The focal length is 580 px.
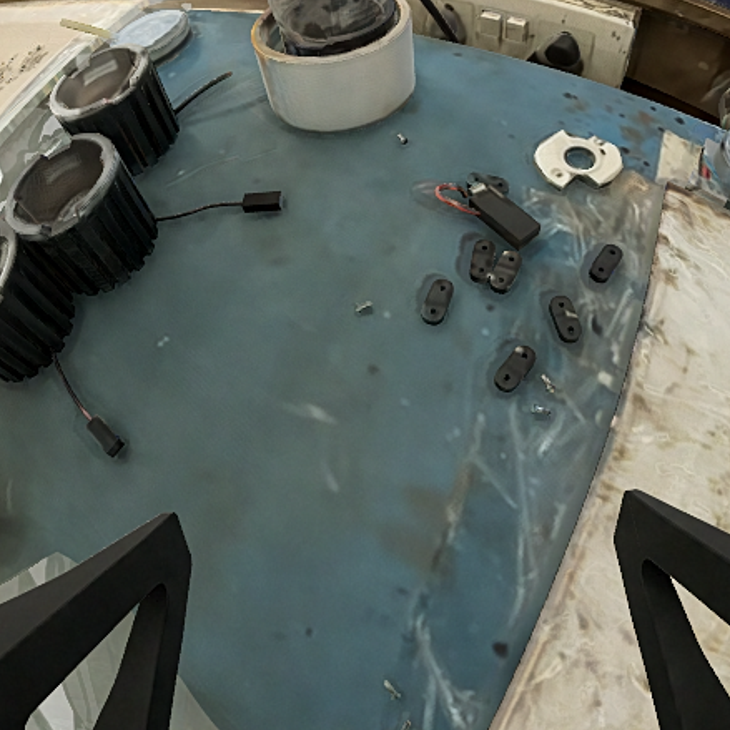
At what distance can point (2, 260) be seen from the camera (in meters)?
0.25

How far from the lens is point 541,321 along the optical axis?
235 millimetres

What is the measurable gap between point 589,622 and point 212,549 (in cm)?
14.3

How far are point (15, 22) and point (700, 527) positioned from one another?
0.62 m

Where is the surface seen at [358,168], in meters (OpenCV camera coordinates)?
(-0.004, -0.099, 0.283)

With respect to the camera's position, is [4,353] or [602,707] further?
[4,353]

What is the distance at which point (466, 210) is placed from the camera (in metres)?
0.26

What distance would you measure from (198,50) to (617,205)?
0.29m

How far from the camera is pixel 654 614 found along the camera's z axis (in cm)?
8.9

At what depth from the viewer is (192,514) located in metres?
0.22

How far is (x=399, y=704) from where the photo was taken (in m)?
0.18

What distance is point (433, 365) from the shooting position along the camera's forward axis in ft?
0.76

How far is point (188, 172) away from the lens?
298 millimetres

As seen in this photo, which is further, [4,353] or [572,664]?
[4,353]

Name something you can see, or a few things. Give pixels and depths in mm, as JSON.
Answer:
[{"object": "black finned heatsink", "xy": [69, 192], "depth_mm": 265}, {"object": "round container", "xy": [158, 32], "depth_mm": 347}]

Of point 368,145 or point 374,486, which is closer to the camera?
point 374,486

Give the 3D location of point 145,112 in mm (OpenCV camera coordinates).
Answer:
(-118, -134, 275)

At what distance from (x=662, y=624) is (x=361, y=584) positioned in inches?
5.07
